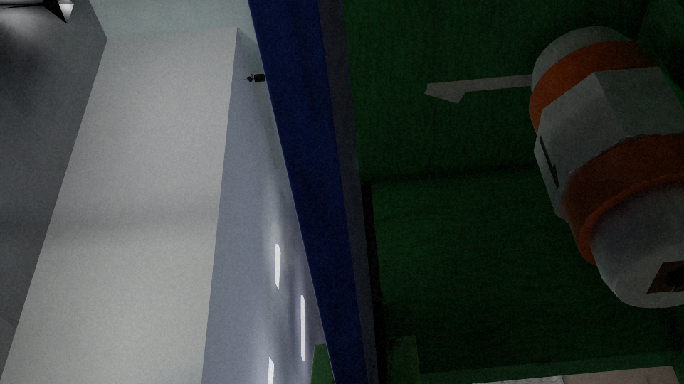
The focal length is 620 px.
(1) How far in the gripper's pointing direction does the white cylinder located at (644, 217) lie beyond the fingertips? No need to be exact.
Solution: 7cm
(2) Side of the white cylinder located at (644, 217) with respect to the end effector: left or right?
Solution: right
(3) Along the approach vector, what's the offset from the TCP to the orange band located at (625, 171)? No need to be exact.
Solution: 8cm
(4) I need to point straight at the orange band located at (625, 171). How much left/right, how much up/down? No need to be exact.
Solution: right by 10cm, up by 3cm
(5) Given the wrist camera frame, should the end effector be moved up or down to point directly at the white cylinder located at (644, 217)?
Solution: up
